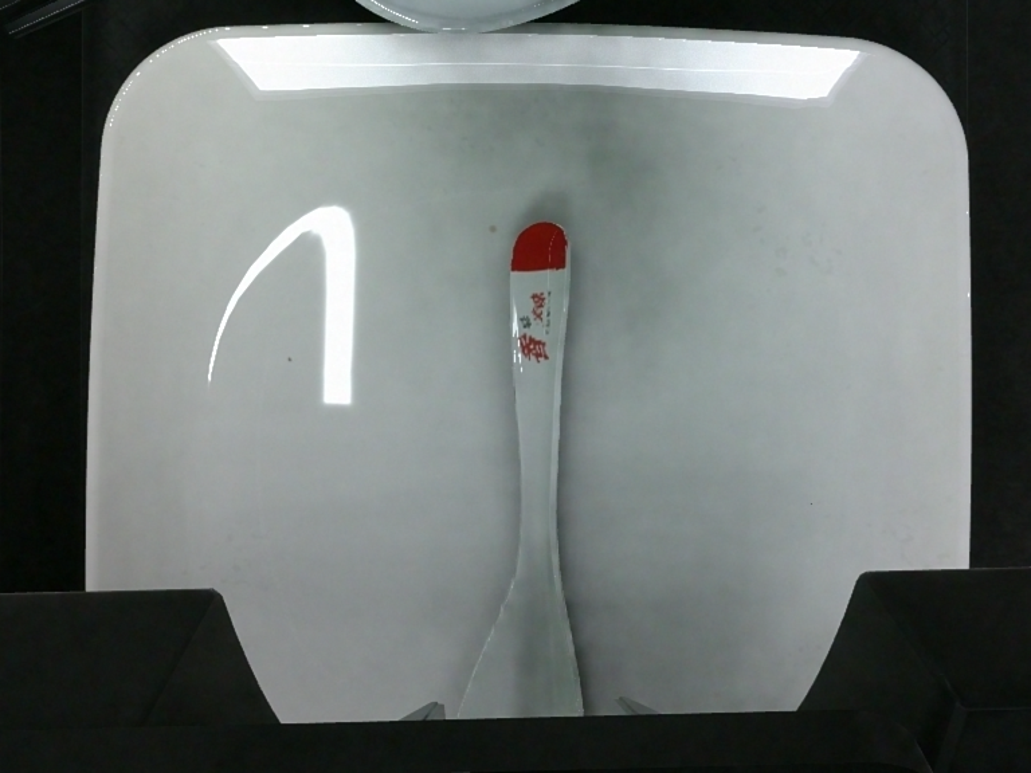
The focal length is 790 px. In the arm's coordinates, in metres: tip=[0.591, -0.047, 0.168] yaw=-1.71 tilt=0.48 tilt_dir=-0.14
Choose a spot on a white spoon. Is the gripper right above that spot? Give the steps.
White spoon: at (514, 658)
Going straight down, the gripper lands at: (524, 614)
Offset right in the picture: about -0.002 m
Offset up in the picture: about -0.011 m
Picture right, in the arm's axes = (cos(yaw), sin(yaw)) = (cos(-1.71), sin(-1.71)) = (-0.139, -0.990)
Picture up, in the arm's axes = (-sin(yaw), cos(yaw)) = (0.990, -0.139)
Move = offset right * picture right + offset up * picture up = -0.002 * (-0.139, -0.990) + (-0.011) * (0.990, -0.139) = (-0.011, 0.004) m
New position = tip + move = (0.591, -0.047) + (-0.011, 0.004) = (0.580, -0.043) m
Length of the move = sqrt((-0.011)^2 + 0.004^2) = 0.012 m
Lined up (within 0.02 m)? 0.012 < 0.02, so yes
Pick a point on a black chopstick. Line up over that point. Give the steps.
Black chopstick: at (57, 11)
Going straight down, the gripper lands at: (524, 614)
Offset right in the picture: about -0.117 m
Offset up in the picture: about 0.165 m
Picture right, in the arm's axes = (cos(yaw), sin(yaw)) = (cos(-1.71), sin(-1.71)) = (-0.139, -0.990)
Picture up, in the arm's axes = (-sin(yaw), cos(yaw)) = (0.990, -0.139)
Move = offset right * picture right + offset up * picture up = -0.117 * (-0.139, -0.990) + 0.165 * (0.990, -0.139) = (0.180, 0.093) m
New position = tip + move = (0.591, -0.047) + (0.180, 0.093) = (0.771, 0.046) m
Length of the move = sqrt(0.180^2 + 0.093^2) = 0.203 m
Lined up already (within 0.02 m)? 0.203 >= 0.02, so no
